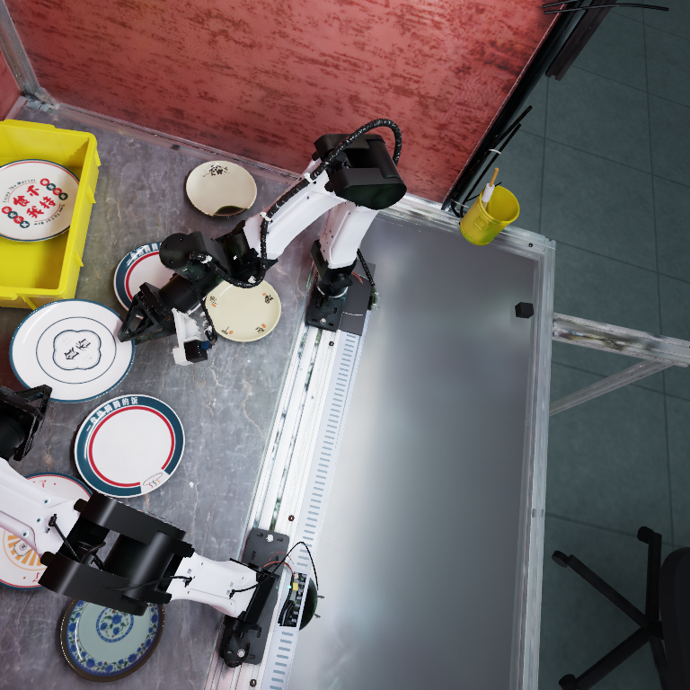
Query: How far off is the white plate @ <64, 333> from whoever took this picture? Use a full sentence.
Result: From where the picture was taken, the white plate @ <64, 333> is about 84.1 centimeters away.
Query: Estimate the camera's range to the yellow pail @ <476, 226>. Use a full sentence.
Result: The picture puts the yellow pail @ <476, 226> at a depth of 117.9 centimeters.
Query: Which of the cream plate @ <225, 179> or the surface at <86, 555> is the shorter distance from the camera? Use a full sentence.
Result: Of the cream plate @ <225, 179> and the surface at <86, 555>, the camera is closer to the surface at <86, 555>.
